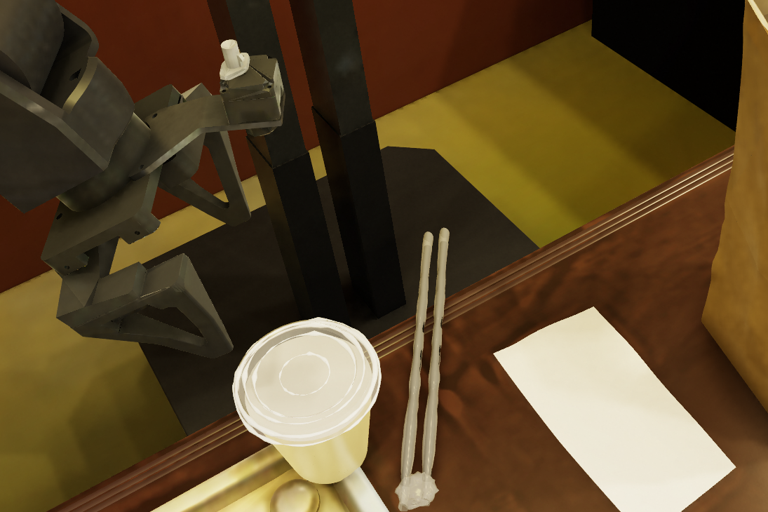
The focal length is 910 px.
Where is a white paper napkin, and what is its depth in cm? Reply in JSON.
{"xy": [666, 477], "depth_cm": 55.6}
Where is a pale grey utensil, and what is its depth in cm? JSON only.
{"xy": [420, 495], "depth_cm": 56.3}
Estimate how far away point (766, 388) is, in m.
0.571
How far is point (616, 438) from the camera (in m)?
0.579
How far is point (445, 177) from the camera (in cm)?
156.9
